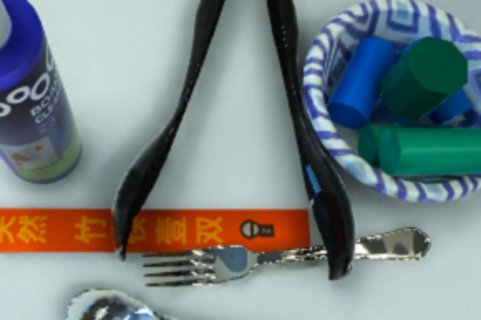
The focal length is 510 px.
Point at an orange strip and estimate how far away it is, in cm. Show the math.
Pixel: (191, 224)
Endpoints: (131, 231), (309, 231)
Size in pixels = 309 − 131 = 178 px
Real size ≈ 11.8 cm
Distance from the camera = focal length × real size / size in pixels = 510 × 11.8 / 178 = 33.8 cm
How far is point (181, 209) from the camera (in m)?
0.337
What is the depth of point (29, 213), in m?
0.324
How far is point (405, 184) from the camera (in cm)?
32.1
